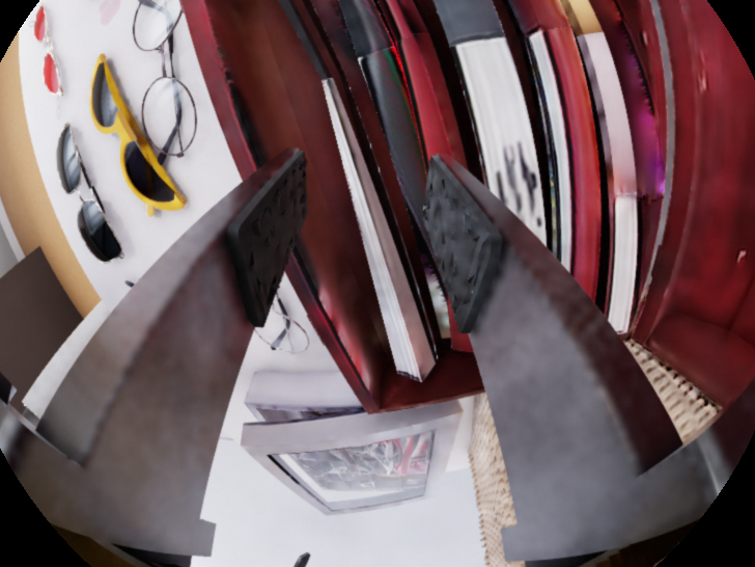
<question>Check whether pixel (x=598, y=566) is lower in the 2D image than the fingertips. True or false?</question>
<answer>True</answer>
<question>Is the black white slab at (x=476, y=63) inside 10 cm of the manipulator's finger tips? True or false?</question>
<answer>True</answer>
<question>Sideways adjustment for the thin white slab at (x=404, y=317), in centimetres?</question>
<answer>Right by 2.2 cm</answer>
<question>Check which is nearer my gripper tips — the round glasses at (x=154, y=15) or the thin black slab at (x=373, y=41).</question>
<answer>The thin black slab</answer>
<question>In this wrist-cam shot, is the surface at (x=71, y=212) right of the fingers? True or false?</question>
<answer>False</answer>
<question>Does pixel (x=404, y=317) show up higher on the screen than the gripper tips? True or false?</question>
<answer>False</answer>
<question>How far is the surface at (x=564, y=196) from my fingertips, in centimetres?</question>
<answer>10.4 cm</answer>
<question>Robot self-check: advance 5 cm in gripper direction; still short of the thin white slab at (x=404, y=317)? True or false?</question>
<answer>False</answer>
